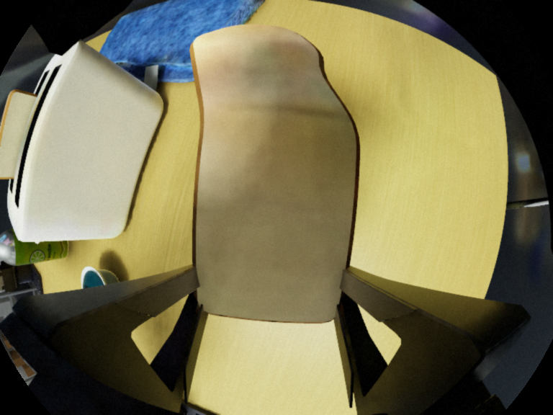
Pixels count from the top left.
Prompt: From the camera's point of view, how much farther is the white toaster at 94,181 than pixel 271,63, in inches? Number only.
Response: 3.9

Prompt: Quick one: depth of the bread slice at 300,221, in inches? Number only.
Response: 3.1

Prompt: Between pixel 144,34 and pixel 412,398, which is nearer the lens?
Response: pixel 412,398

